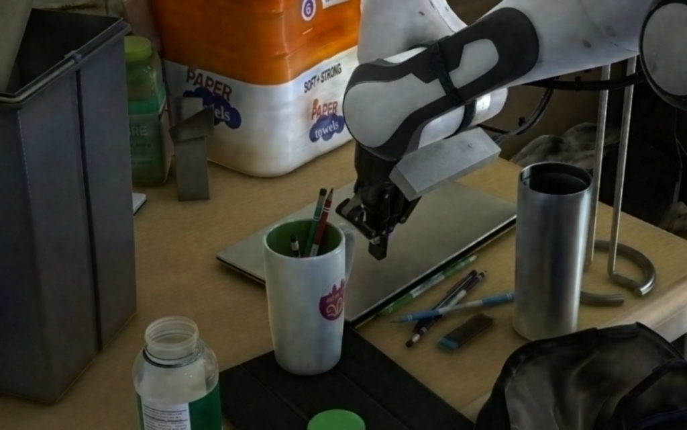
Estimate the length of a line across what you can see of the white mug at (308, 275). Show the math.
True size ≈ 16.7 cm
Opposite edges: (308, 218), (308, 375)
Size in pixels = 375 − 218 = 157 px
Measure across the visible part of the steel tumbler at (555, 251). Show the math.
True size ≈ 7.5 cm
Opposite edges: (515, 249), (584, 253)
Size in pixels = √((584 − 515)² + (253 − 249)²) = 69 px
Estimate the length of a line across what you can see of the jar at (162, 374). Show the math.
True size ≈ 7.9 cm
Opposite edges: (132, 377), (218, 371)
Size in pixels = √((218 − 132)² + (377 − 371)²) = 86 px
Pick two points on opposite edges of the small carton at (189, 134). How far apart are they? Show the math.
True size ≈ 14.2 cm
Opposite edges: (189, 97), (189, 200)
Size in pixels = 200 − 97 = 103 px
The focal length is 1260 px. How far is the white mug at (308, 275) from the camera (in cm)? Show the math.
Depth = focal length × true size / size in pixels = 1260 × 16.7 / 157 = 134.0 cm
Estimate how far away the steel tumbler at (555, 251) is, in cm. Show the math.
Depth = focal length × true size / size in pixels = 1260 × 7.5 / 69 = 137.0 cm
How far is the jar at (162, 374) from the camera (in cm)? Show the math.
Depth = focal length × true size / size in pixels = 1260 × 7.9 / 86 = 115.7 cm
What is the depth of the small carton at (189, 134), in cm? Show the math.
Depth = focal length × true size / size in pixels = 1260 × 14.2 / 103 = 173.7 cm
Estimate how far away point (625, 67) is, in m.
2.472
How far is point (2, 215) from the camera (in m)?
1.225
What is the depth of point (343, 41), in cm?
180.6
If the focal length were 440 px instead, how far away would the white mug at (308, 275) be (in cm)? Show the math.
Depth = focal length × true size / size in pixels = 440 × 16.7 / 157 = 46.8 cm
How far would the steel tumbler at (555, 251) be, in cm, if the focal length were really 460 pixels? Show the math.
Depth = focal length × true size / size in pixels = 460 × 7.5 / 69 = 50.0 cm
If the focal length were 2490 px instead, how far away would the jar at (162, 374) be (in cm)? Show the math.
Depth = focal length × true size / size in pixels = 2490 × 7.9 / 86 = 228.7 cm
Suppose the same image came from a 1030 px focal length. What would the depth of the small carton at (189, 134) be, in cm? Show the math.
Depth = focal length × true size / size in pixels = 1030 × 14.2 / 103 = 142.0 cm
